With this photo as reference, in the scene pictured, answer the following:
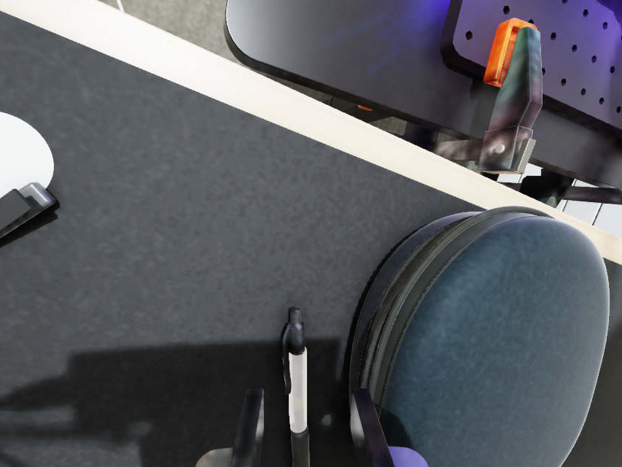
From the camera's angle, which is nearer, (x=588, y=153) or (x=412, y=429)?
(x=412, y=429)

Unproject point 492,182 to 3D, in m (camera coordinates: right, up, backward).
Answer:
(0.129, 0.036, -0.220)

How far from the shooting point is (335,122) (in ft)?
0.55

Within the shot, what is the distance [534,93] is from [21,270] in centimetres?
30.2

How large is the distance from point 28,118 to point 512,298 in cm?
22.9

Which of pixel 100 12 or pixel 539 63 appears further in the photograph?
pixel 539 63

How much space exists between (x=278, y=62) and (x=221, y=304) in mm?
149

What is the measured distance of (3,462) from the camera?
140mm

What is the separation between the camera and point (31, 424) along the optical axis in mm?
141

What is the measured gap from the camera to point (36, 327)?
5.24 inches

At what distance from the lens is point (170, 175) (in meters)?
0.14

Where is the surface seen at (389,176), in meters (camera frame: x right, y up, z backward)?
(0.047, 0.034, -0.184)

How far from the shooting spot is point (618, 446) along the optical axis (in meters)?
0.38

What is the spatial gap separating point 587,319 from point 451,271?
0.10 meters

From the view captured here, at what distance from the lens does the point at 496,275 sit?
0.14 meters

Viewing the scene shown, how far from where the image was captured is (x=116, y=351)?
0.486ft

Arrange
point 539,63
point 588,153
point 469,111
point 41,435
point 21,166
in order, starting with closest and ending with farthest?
point 21,166, point 41,435, point 539,63, point 469,111, point 588,153
